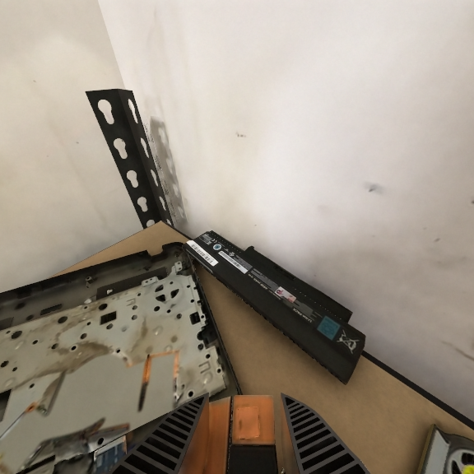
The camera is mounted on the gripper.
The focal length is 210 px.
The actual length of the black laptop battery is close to 0.205m.
